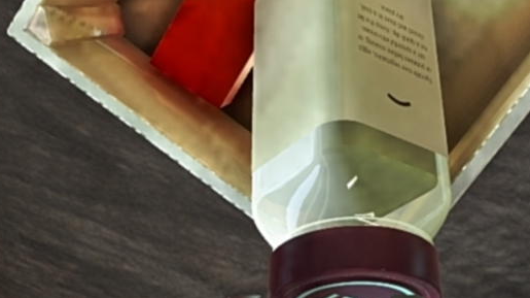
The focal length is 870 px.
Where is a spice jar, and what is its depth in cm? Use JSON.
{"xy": [339, 107], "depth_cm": 21.7}
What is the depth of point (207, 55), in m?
0.287
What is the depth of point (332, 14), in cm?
23.2
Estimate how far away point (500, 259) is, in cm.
30.3
